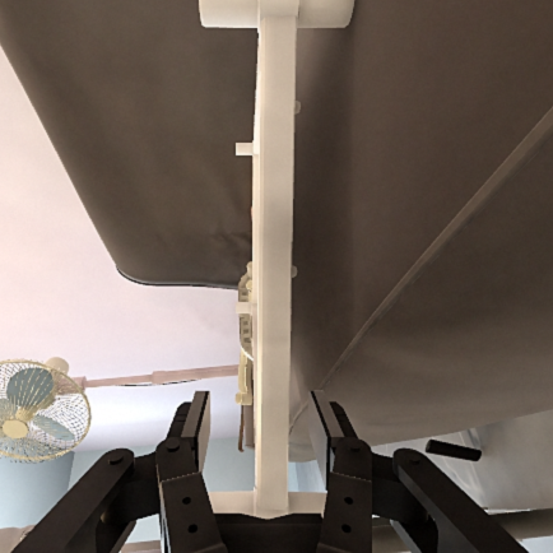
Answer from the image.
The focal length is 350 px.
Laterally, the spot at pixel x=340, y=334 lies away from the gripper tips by 5 cm to the right.
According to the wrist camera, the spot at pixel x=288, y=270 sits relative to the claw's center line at 6 cm up.
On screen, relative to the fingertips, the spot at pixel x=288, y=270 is higher.
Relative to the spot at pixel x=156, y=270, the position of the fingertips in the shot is lower.
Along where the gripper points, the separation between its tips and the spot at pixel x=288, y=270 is 2 cm.
